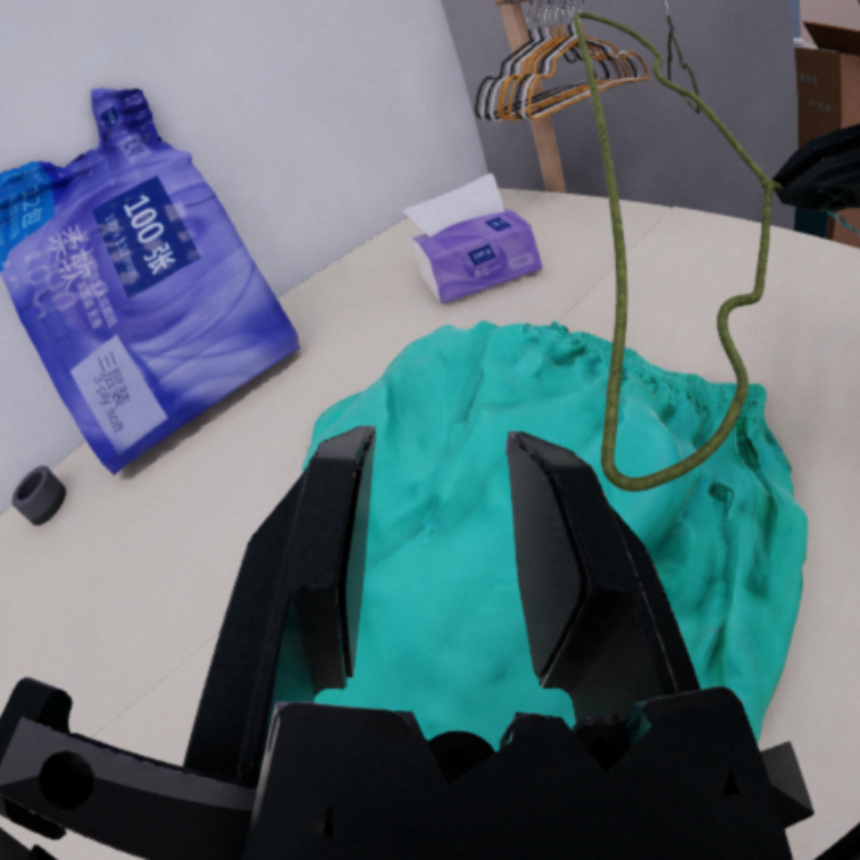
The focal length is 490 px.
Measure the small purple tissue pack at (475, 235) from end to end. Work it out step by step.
Actual span ≈ 12.5 cm
Endpoints: (417, 257), (522, 219)
Span in the image = √((522 − 417)² + (257 − 219)²) = 112 px
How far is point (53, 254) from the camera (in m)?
0.388
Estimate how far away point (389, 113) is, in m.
0.690
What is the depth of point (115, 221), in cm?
41.4
